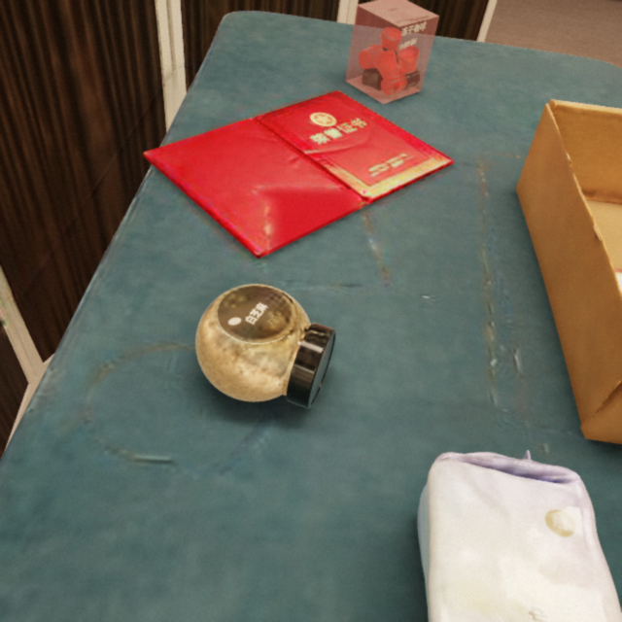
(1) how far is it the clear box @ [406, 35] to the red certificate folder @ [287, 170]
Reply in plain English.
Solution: The distance of the clear box @ [406, 35] from the red certificate folder @ [287, 170] is about 272 millimeters.
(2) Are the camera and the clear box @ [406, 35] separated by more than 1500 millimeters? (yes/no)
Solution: no
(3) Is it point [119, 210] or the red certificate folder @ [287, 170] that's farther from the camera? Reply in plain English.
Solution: Depth comparison of point [119, 210] and the red certificate folder @ [287, 170]: the farther is point [119, 210].
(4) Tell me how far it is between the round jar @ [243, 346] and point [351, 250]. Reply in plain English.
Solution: Measured in 3D, the distance from the round jar @ [243, 346] to point [351, 250] is 230 millimeters.
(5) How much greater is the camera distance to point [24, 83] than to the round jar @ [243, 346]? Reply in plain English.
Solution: Behind the round jar @ [243, 346], at a greater camera distance, sits point [24, 83], by 507 millimeters.
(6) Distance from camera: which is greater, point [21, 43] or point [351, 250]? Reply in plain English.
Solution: Comparing point [351, 250] and point [21, 43], the more distant object is point [21, 43].
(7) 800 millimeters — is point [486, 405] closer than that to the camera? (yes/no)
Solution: yes
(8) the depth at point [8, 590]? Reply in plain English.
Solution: In this image, the depth of point [8, 590] is roughly 355 millimeters.
